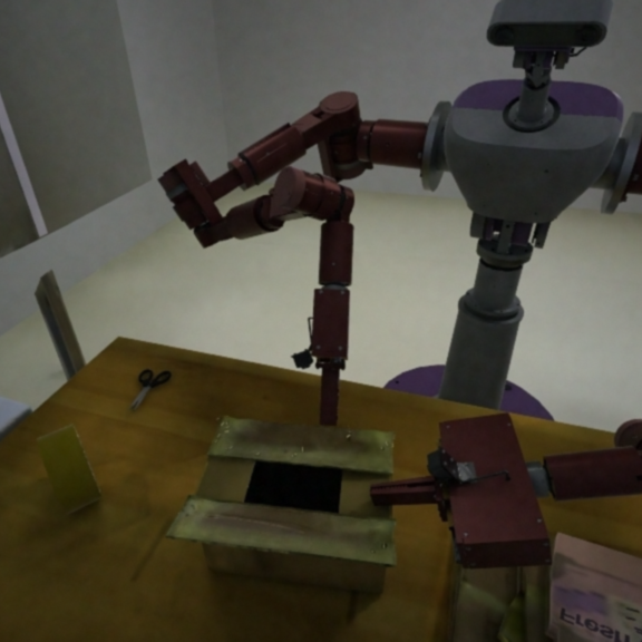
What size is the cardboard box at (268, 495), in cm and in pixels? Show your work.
Actual size ≈ 23.5 cm
Endpoints: (197, 486), (392, 513)
Apparent size = √((392 − 197)² + (513 − 486)²) = 197 px
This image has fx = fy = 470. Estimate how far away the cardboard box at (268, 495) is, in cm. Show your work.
Distance from the camera = focal length × actual size / apparent size = 470 × 23.5 / 197 = 56.1 cm
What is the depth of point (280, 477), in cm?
71.3
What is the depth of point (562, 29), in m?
0.65
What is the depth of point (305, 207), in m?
0.62
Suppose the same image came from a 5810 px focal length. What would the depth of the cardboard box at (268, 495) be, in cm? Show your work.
Distance from the camera = focal length × actual size / apparent size = 5810 × 23.5 / 197 = 693.1 cm
